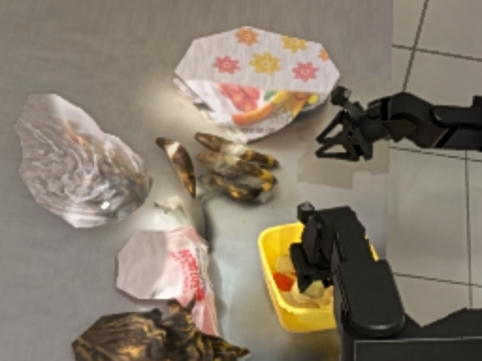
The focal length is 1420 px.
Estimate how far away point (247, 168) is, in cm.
277.4
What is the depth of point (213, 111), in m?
2.89
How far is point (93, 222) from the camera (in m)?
2.58
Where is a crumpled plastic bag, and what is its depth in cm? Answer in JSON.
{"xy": [72, 145], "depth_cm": 267.6}
